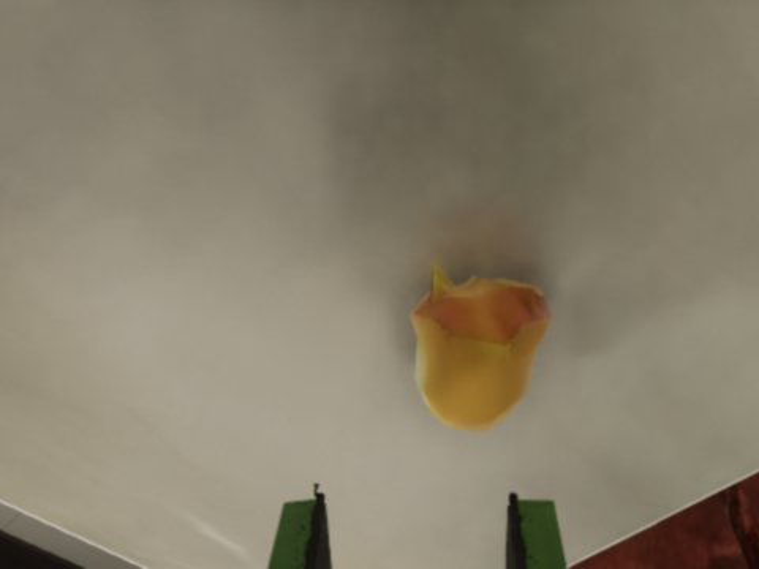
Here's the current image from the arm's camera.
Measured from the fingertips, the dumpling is 5 cm away.
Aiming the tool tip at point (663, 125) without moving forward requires 5 cm to the right and 8 cm up.
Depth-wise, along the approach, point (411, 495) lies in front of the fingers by 6 cm.
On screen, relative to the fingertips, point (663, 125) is higher.
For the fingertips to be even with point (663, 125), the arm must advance 4 cm.
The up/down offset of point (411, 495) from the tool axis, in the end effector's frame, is 4 cm down.
